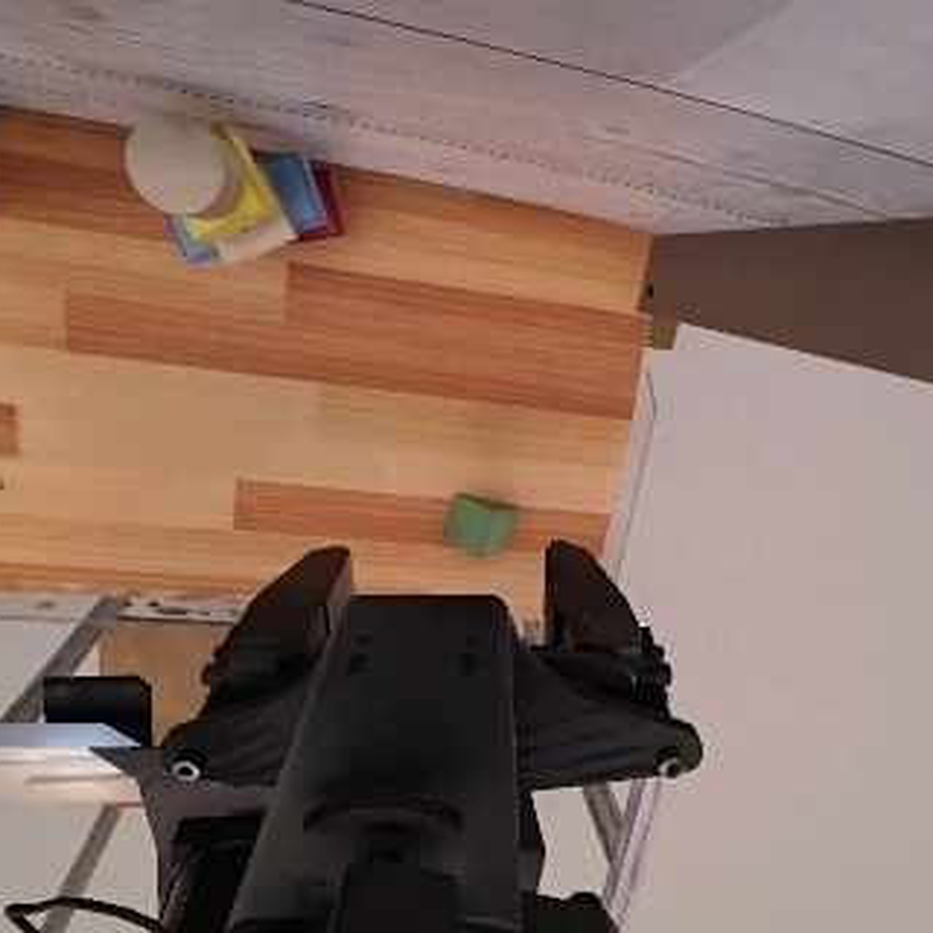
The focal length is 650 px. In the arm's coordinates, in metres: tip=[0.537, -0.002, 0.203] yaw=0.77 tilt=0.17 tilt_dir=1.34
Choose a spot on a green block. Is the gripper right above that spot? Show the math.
Green block: at (470, 529)
Where the gripper would land: (420, 413)
Offset right in the picture ≈ 0.026 m
Offset up in the picture ≈ -0.066 m
Picture right, in the arm's axes = (cos(yaw), sin(yaw)) = (cos(0.77), sin(0.77)) = (0.718, 0.696)
Picture up, in the arm's axes = (-sin(yaw), cos(yaw)) = (-0.696, 0.718)
Move = offset right × picture right + offset up × picture up = 0.026 × (0.718, 0.696) + (-0.066) × (-0.696, 0.718) = (0.065, -0.029) m
Goal = tip + move = (0.537, -0.002) + (0.065, -0.029) = (0.602, -0.031) m
Distance to move = √(0.065² + (-0.029)²) = 0.071 m
Lined up (within 0.02 m)? 0.071 ≥ 0.02, so no
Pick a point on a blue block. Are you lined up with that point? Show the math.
Blue block: at (298, 190)
Where the gripper would land: (420, 413)
Offset right in the picture ≈ -0.049 m
Offset up in the picture ≈ 0.109 m
Picture right, in the arm's axes = (cos(yaw), sin(yaw)) = (cos(0.77), sin(0.77)) = (0.718, 0.696)
Picture up, in the arm's axes = (-sin(yaw), cos(yaw)) = (-0.696, 0.718)
Move = offset right × picture right + offset up × picture up = -0.049 × (0.718, 0.696) + 0.109 × (-0.696, 0.718) = (-0.111, 0.044) m
Goal = tip + move = (0.537, -0.002) + (-0.111, 0.044) = (0.426, 0.042) m
Distance to move = √((-0.111)² + 0.044²) = 0.119 m
Lined up (within 0.02 m)? 0.119 ≥ 0.02, so no
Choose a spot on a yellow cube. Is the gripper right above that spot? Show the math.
Yellow cube: at (205, 231)
Where the gripper would land: (420, 413)
Offset right in the picture ≈ -0.076 m
Offset up in the picture ≈ 0.092 m
Picture right, in the arm's axes = (cos(yaw), sin(yaw)) = (cos(0.77), sin(0.77)) = (0.718, 0.696)
Picture up, in the arm's axes = (-sin(yaw), cos(yaw)) = (-0.696, 0.718)
Move = offset right × picture right + offset up × picture up = -0.076 × (0.718, 0.696) + 0.092 × (-0.696, 0.718) = (-0.119, 0.013) m
Goal = tip + move = (0.537, -0.002) + (-0.119, 0.013) = (0.418, 0.011) m
Distance to move = √((-0.119)² + 0.013²) = 0.120 m
Lined up (within 0.02 m)? 0.120 ≥ 0.02, so no
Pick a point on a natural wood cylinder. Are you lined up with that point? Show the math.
Natural wood cylinder: at (208, 179)
Where the gripper would land: (420, 413)
Offset right in the picture ≈ -0.066 m
Offset up in the picture ≈ 0.106 m
Picture right, in the arm's axes = (cos(yaw), sin(yaw)) = (cos(0.77), sin(0.77)) = (0.718, 0.696)
Picture up, in the arm's axes = (-sin(yaw), cos(yaw)) = (-0.696, 0.718)
Move = offset right × picture right + offset up × picture up = -0.066 × (0.718, 0.696) + 0.106 × (-0.696, 0.718) = (-0.121, 0.030) m
Goal = tip + move = (0.537, -0.002) + (-0.121, 0.030) = (0.416, 0.028) m
Distance to move = √((-0.121)² + 0.030²) = 0.125 m
Lined up (within 0.02 m)? 0.125 ≥ 0.02, so no
